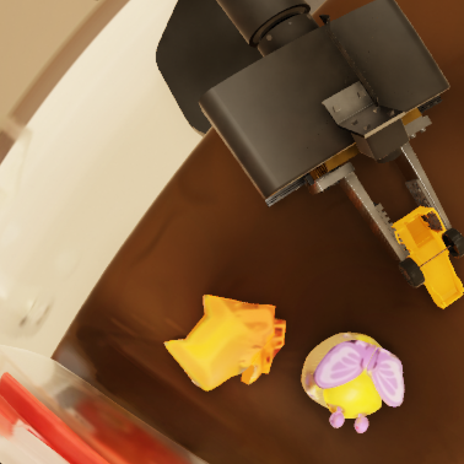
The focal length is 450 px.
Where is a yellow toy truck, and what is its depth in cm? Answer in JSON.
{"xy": [430, 259], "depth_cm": 28.3}
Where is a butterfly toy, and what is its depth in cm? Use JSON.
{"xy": [334, 367], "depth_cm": 27.1}
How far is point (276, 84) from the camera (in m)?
0.247
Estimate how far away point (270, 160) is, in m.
0.255
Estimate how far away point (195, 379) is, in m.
0.296
